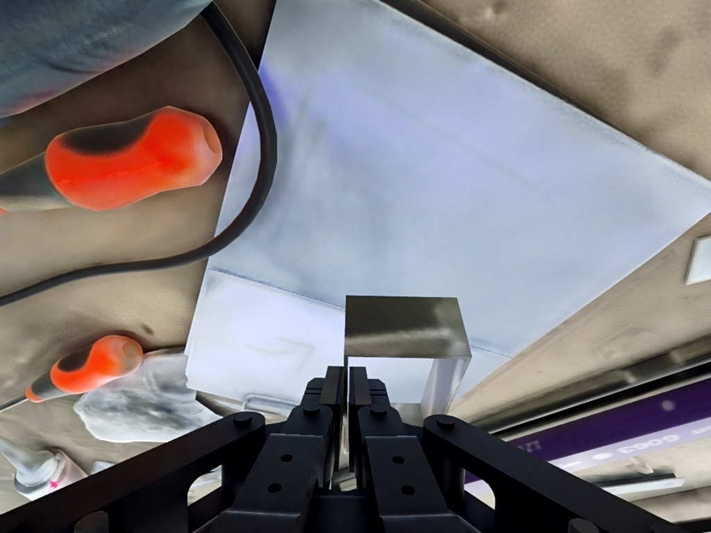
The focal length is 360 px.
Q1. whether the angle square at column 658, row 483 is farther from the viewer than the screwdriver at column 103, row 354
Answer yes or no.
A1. Yes.

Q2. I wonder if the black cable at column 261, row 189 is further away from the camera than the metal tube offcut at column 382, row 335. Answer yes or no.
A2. Yes.

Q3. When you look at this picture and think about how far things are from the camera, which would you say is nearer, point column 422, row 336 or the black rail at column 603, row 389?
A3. Point column 422, row 336.

